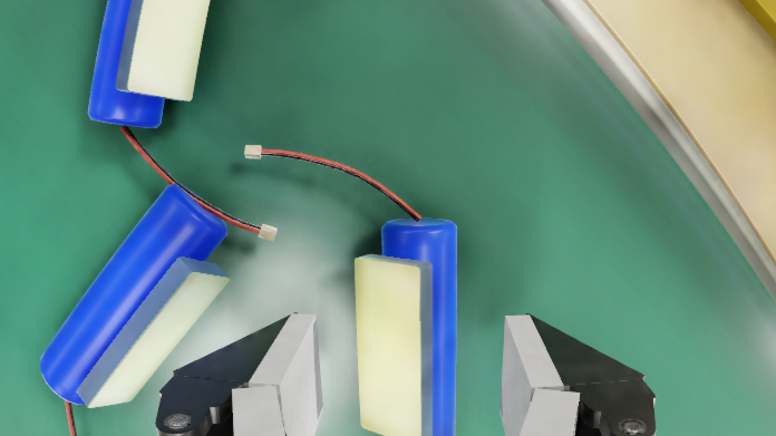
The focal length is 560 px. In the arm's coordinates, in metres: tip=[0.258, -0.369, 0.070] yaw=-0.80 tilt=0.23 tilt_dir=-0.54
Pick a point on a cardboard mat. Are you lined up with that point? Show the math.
Cardboard mat: at (721, 87)
Where the gripper would land: (406, 356)
Gap right in the picture: about 0.104 m
Gap up in the picture: about 0.072 m
Picture right, in the arm's axes = (cos(yaw), sin(yaw)) = (cos(-0.80), sin(-0.80)) = (0.697, -0.717)
Picture up, in the arm's axes = (-sin(yaw), cos(yaw)) = (0.717, 0.697)
Move = gap right * picture right + gap up * picture up = 0.104 * (0.697, -0.717) + 0.072 * (0.717, 0.697) = (0.124, -0.024) m
Target = tip + move = (0.258, -0.369) + (0.124, -0.024) = (0.382, -0.393) m
Length of the move = sqrt(0.124^2 + (-0.024)^2) = 0.126 m
Lined up (within 0.02 m)? 0.126 >= 0.02, so no
